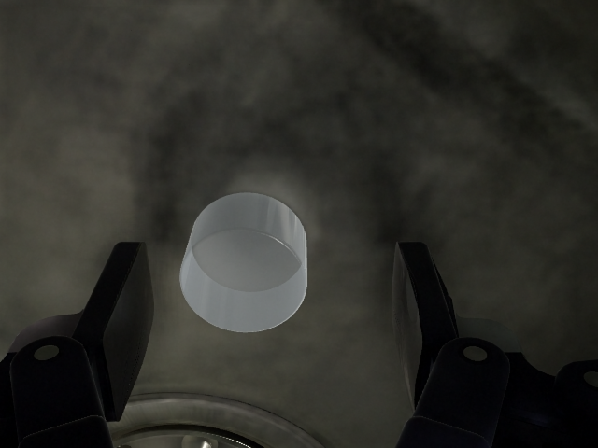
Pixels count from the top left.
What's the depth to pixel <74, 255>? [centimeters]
Around 16.6 cm.
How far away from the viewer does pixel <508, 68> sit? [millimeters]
Around 139 mm.
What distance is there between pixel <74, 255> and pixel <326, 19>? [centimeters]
Around 8.7 cm.
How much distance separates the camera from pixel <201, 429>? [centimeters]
Around 20.0 cm.
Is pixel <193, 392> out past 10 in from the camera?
No.
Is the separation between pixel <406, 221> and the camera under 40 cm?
Yes.
